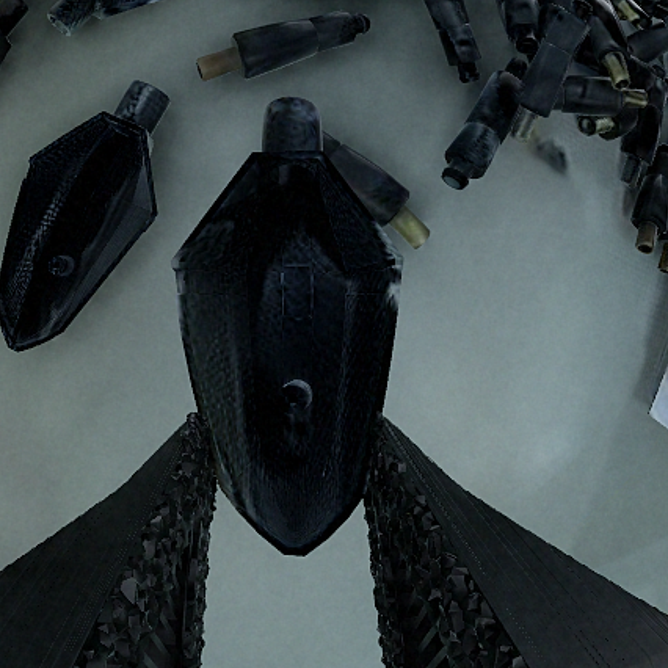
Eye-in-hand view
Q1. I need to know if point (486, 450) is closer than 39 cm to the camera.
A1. yes

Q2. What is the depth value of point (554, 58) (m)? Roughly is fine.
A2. around 0.14 m

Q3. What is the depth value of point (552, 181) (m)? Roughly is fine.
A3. around 0.18 m

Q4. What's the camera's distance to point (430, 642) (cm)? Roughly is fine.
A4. around 6 cm

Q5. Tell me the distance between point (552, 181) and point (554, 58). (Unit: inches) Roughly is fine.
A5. around 2 in

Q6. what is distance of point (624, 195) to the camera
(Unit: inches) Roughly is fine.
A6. around 8 in

